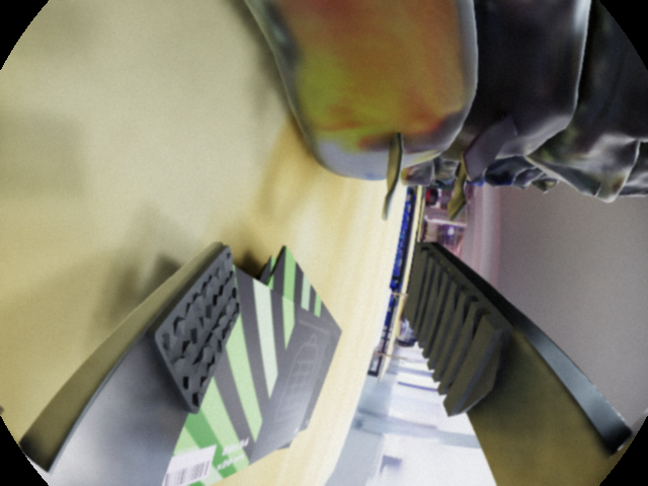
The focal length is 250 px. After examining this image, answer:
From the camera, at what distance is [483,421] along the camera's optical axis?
0.032 meters

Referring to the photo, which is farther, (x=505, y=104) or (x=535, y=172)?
(x=535, y=172)

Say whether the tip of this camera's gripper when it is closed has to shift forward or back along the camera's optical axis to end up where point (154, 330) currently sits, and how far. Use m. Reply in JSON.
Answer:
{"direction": "back", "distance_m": 0.039}

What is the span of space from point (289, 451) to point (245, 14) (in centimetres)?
46.0

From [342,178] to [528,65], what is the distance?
0.230 metres

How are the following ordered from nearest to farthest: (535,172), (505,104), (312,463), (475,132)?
(505,104) → (475,132) → (312,463) → (535,172)

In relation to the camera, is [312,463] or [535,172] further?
[535,172]

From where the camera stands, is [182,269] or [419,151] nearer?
[182,269]

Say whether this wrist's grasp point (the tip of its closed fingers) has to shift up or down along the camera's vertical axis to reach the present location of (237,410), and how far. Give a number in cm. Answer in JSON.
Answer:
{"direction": "down", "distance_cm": 8.5}

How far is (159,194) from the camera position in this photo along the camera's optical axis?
0.092m

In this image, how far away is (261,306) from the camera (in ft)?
0.431

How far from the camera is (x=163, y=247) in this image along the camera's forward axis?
0.321ft

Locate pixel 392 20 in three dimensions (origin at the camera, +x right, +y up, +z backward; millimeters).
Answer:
(28, 93, -74)

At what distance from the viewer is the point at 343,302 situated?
38.0 cm

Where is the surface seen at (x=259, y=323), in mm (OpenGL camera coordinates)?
(-35, -44, -131)

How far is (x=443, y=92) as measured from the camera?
105 millimetres

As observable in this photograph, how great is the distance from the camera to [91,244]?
0.214ft

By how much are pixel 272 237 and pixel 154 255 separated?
95 millimetres

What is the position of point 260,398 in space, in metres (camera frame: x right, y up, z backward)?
(-0.041, -0.102, -0.140)

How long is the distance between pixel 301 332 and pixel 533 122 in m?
0.236

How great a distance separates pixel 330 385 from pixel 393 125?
41.6cm

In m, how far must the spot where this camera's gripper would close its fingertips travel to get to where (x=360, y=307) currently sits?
0.461

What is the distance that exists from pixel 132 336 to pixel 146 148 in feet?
0.284

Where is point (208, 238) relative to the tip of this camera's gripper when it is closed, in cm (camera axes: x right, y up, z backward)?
(-6.1, 1.3, -5.4)

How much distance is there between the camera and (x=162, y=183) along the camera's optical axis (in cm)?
9.2

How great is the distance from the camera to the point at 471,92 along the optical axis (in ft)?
0.359

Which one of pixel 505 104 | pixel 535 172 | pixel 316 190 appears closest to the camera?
pixel 505 104
